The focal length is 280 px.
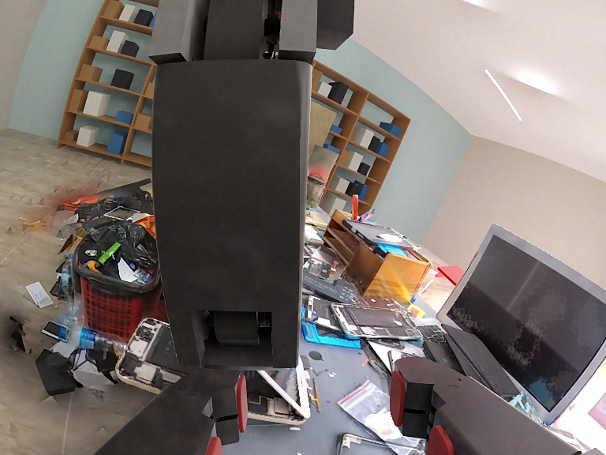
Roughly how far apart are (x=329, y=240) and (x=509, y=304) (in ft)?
1.331

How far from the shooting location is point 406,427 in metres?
0.129

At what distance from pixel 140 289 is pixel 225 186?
37.40 inches

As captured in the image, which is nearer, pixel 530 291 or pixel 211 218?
pixel 211 218

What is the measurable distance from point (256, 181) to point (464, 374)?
395mm

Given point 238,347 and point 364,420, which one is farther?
point 364,420

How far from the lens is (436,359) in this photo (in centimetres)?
33.8

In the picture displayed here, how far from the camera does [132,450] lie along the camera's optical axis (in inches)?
2.44

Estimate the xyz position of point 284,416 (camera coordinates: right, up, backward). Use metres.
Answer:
(-0.015, -0.150, -0.190)

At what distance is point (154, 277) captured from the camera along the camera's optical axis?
89.8 centimetres

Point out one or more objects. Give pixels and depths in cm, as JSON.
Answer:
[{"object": "open phone", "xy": [366, 326], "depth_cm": 38.3}]

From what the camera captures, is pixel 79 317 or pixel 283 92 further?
pixel 79 317

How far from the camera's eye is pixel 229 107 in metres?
0.061

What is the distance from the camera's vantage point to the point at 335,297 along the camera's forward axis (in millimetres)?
441

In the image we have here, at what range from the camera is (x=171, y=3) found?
51 mm

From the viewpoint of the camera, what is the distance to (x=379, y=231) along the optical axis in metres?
0.561

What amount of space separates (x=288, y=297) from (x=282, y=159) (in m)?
0.037

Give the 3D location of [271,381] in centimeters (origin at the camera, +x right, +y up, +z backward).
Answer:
(-2.1, -10.3, -17.0)
